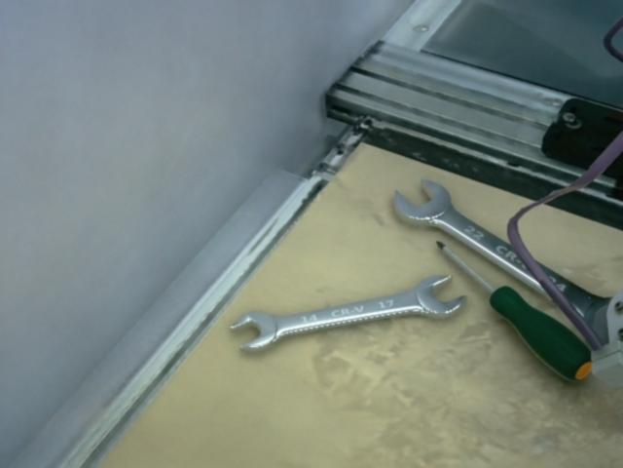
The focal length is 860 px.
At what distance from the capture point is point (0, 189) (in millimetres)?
495

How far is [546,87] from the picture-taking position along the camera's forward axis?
2.575 ft

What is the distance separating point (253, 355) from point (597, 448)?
240mm

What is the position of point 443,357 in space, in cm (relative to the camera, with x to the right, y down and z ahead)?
(9.3, 8.7, 60.2)

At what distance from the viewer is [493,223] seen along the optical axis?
68.4 centimetres

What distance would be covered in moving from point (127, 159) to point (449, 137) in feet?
0.997

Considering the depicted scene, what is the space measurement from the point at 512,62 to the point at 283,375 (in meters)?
0.396

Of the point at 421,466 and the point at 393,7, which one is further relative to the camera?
the point at 393,7

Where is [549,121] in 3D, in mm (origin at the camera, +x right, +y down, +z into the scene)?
(210, -99, 755)

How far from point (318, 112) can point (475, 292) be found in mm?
264

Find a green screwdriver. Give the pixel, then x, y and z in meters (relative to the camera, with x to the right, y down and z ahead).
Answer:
[546,344], at (0.157, 0.074, 0.572)

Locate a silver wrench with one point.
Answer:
[498,253]

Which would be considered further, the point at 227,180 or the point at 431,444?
the point at 227,180

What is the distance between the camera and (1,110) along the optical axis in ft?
1.558

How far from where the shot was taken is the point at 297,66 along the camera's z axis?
747 mm

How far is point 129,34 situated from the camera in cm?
54.4

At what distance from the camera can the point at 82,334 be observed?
0.613 metres

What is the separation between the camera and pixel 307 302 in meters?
0.644

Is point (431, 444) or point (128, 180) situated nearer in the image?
point (431, 444)
